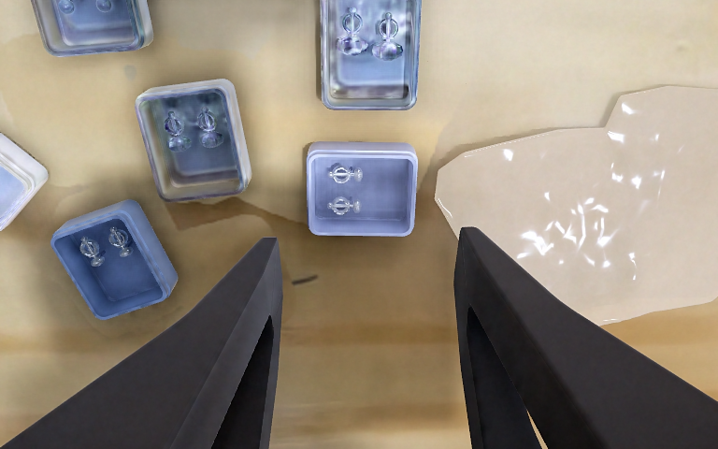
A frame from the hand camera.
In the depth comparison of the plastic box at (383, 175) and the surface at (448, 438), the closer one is the plastic box at (383, 175).
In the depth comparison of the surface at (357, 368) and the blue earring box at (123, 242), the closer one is the blue earring box at (123, 242).
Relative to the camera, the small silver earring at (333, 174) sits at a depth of 14.0cm.
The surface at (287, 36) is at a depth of 13.4cm.
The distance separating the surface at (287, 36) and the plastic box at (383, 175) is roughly 3.8cm.
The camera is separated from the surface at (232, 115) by 13.2cm.
